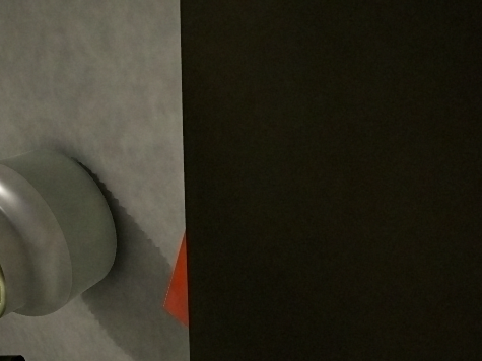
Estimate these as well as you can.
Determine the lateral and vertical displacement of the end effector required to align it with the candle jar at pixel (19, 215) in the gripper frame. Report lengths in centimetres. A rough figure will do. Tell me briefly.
You'd move 12 centimeters to the left and 4 centimeters down.
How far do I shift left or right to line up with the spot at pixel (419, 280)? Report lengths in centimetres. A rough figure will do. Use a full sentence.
Relative to the jaws, the side-to-side position of the spot at pixel (419, 280) is 3 centimeters to the right.
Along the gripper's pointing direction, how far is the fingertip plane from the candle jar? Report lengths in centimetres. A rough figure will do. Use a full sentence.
Moving straight along its axis, the tool tip reaches the level of the candle jar after 20 centimeters.
